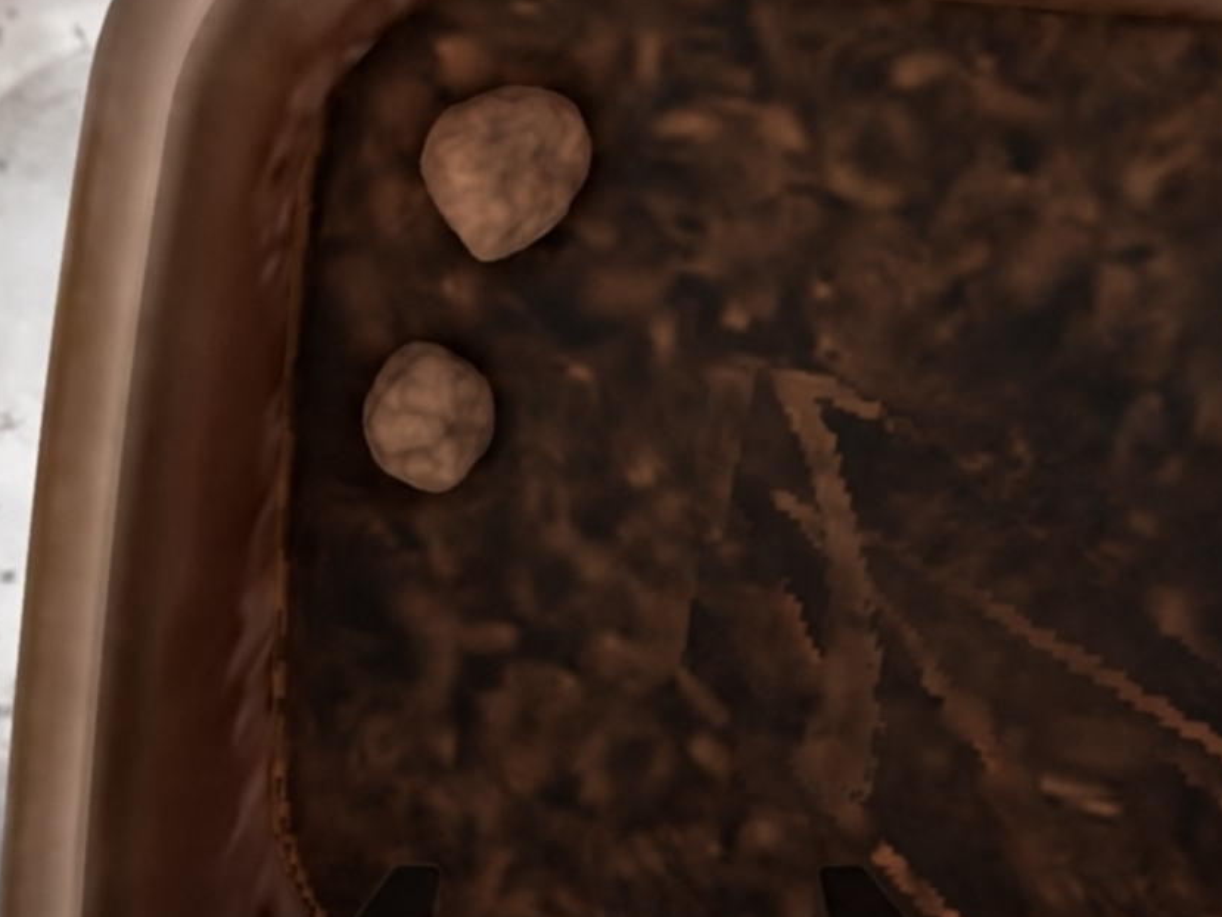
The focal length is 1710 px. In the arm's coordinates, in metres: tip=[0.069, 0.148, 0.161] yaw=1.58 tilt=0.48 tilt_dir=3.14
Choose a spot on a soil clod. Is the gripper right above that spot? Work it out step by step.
Soil clod: at (507, 152)
Spot straight below the gripper: (614, 683)
Gap right in the picture ≈ -0.015 m
Gap up in the picture ≈ 0.079 m
Picture right, in the arm's axes = (cos(yaw), sin(yaw)) = (cos(1.58), sin(1.58)) = (-0.009, 1.000)
Picture up, in the arm's axes = (-sin(yaw), cos(yaw)) = (-1.000, -0.009)
Move = gap right × picture right + gap up × picture up = -0.015 × (-0.009, 1.000) + 0.079 × (-1.000, -0.009) = (-0.079, -0.016) m
New position = tip + move = (0.069, 0.148) + (-0.079, -0.016) = (-0.010, 0.132) m
Length of the move = √((-0.079)² + (-0.016)²) = 0.081 m
Lined up (within 0.02 m)? 0.081 ≥ 0.02, so no
